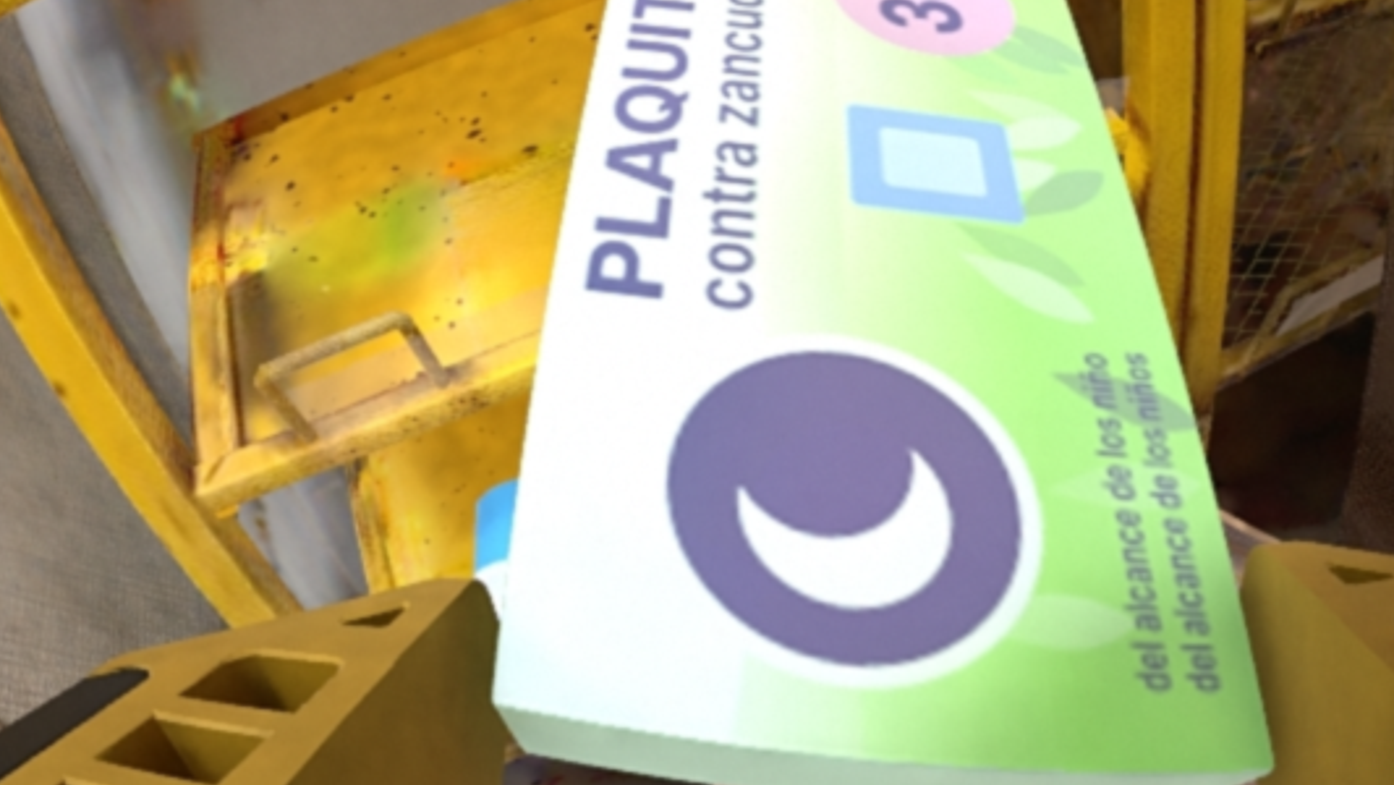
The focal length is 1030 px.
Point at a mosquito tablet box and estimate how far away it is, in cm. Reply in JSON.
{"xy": [801, 132], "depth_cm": 12.7}
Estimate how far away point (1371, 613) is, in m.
0.069
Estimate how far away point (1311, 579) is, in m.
0.078
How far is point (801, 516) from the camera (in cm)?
9.4
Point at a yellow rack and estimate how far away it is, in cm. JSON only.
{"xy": [302, 294], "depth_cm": 30.8}
